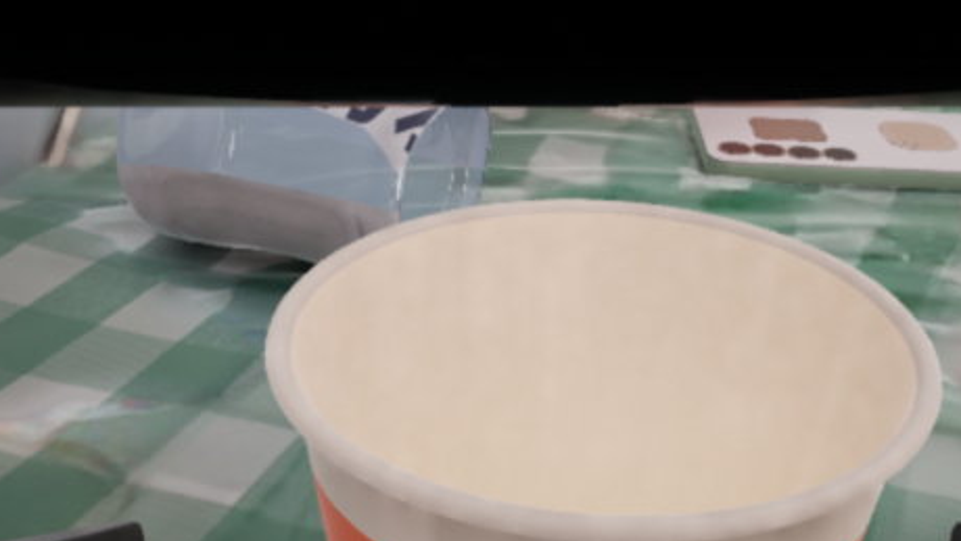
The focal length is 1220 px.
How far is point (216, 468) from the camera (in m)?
0.323
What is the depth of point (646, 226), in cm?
20.7
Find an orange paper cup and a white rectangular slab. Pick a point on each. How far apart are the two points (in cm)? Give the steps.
Orange paper cup: pixel (646, 452), depth ≈ 22.3 cm
White rectangular slab: pixel (822, 159), depth ≈ 51.7 cm
Gap in the image plane ≈ 14.7 cm
Depth gap = 51.7 - 22.3 = 29.4 cm
Straight-line distance = √(gap in the image plane² + depth gap²) = √(14.7² + 29.4²) = 32.9 cm
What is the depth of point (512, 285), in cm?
20.9
